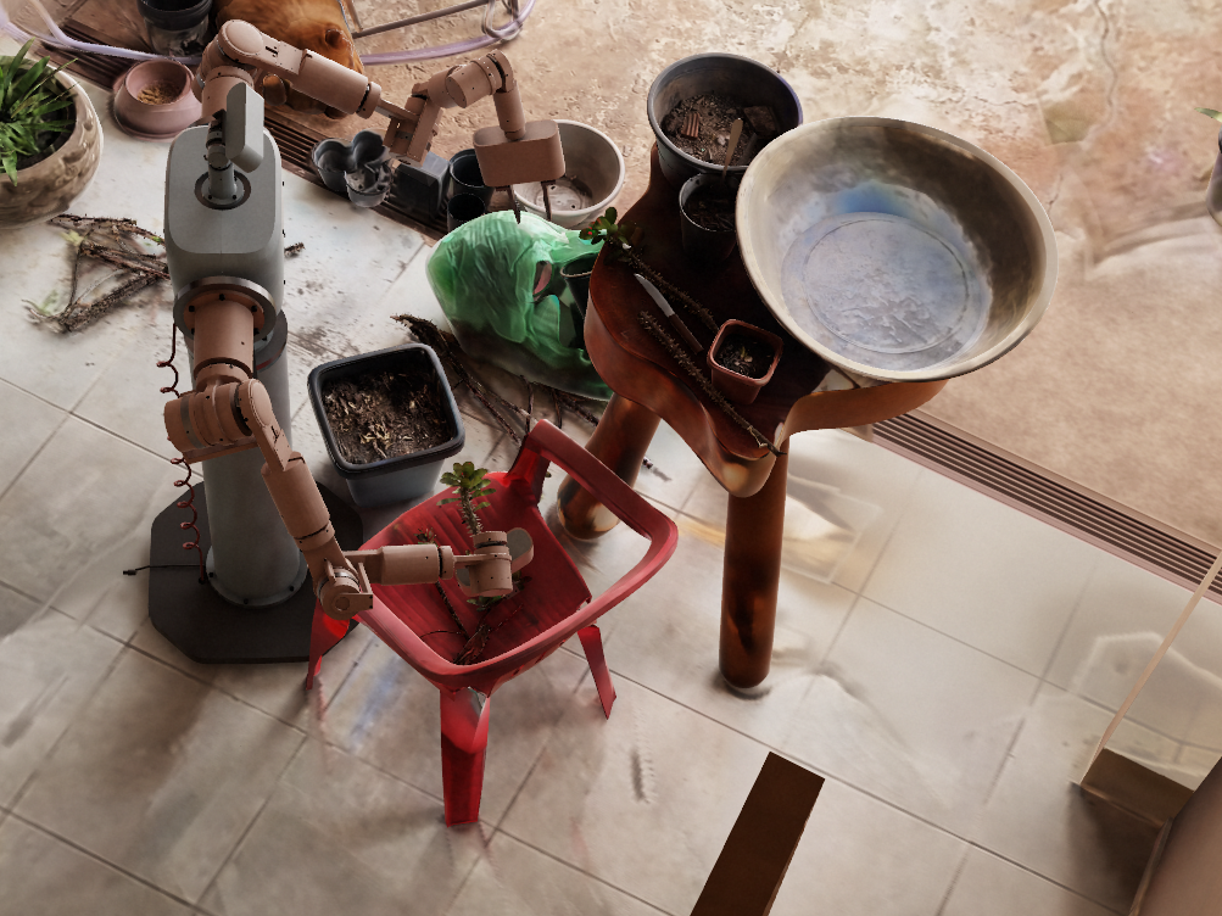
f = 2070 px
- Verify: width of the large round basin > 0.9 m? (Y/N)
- N
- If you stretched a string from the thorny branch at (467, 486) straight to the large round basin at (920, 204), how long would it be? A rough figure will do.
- 1.0 m
